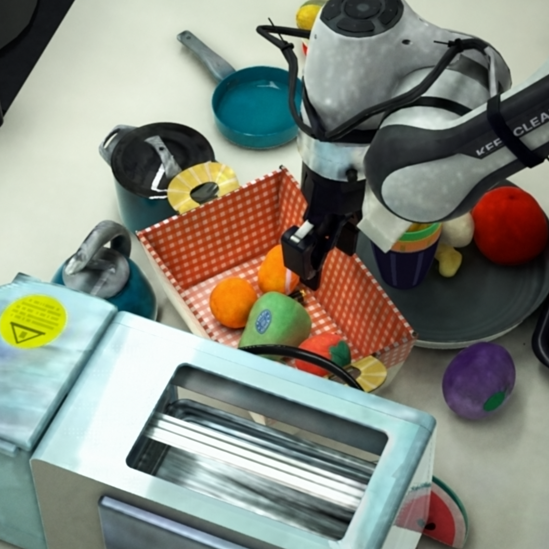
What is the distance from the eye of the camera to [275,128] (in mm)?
2188

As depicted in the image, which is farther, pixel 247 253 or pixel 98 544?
pixel 247 253

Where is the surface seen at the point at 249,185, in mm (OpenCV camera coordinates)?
(-27, -94, 2008)

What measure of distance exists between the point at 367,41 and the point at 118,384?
392mm

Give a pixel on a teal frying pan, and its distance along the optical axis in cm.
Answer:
(257,113), 220.4 cm

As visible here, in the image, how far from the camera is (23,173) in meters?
2.15

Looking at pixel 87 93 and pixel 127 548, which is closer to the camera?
pixel 127 548

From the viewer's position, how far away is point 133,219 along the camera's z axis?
6.773 ft

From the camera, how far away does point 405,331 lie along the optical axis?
188.9 cm

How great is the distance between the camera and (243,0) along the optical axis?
7.633 feet

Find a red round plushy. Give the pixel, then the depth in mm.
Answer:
(500, 211), 2006 mm

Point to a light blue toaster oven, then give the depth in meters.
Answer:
(82,388), 1.717 meters

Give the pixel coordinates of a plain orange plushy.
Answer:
(232, 297)

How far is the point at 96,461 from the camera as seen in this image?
1.67 meters

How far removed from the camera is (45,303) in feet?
5.82

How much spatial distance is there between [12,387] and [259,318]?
1.071 ft

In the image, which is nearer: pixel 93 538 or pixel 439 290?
pixel 93 538

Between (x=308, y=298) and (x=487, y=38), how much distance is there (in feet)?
1.50

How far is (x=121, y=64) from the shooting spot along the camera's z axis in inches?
89.00

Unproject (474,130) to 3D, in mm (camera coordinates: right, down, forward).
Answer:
(161, -115, 1520)

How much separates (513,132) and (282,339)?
0.51 meters

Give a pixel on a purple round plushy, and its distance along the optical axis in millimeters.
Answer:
(480,390), 1890 millimeters
